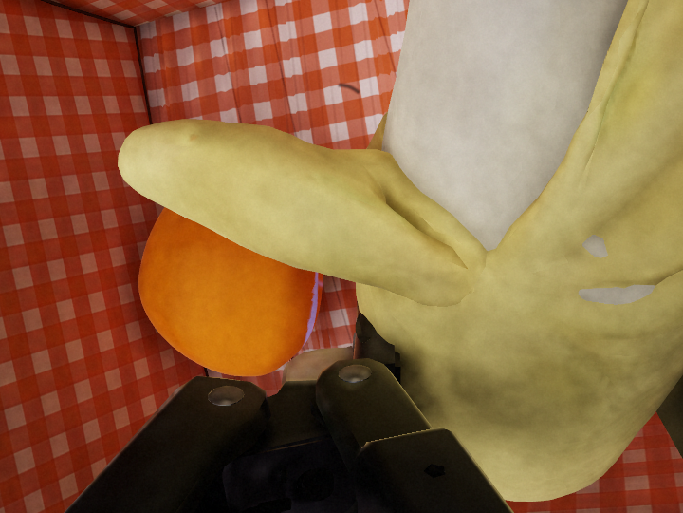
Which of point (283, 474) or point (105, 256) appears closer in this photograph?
point (283, 474)

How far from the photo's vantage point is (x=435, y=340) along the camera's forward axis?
129 mm

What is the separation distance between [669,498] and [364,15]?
5.73 inches

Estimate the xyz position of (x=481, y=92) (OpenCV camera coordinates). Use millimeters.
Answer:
(18, -21, 111)

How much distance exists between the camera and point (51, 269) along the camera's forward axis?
0.216m

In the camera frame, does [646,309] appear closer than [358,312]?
Yes

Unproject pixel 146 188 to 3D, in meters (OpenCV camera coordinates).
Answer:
(-0.032, -0.011, 0.142)

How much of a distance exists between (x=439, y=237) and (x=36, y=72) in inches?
5.68

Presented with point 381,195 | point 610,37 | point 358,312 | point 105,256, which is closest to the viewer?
point 610,37

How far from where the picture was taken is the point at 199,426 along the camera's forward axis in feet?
0.370

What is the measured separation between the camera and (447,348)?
0.425ft

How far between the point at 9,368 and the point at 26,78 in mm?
73

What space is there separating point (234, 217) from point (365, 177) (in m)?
0.022

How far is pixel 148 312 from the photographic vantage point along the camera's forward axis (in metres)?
0.221

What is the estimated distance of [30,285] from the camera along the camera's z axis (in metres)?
0.210

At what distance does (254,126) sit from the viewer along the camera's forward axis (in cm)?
13.0

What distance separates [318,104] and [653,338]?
5.76 inches

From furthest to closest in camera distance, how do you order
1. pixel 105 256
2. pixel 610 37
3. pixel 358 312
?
pixel 105 256 > pixel 358 312 > pixel 610 37

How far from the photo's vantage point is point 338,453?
0.121m

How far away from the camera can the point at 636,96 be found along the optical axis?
0.095 metres

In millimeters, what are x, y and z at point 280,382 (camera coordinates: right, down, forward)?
(-18, 38, 256)

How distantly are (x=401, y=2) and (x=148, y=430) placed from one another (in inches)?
6.31

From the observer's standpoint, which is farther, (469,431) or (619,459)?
(619,459)
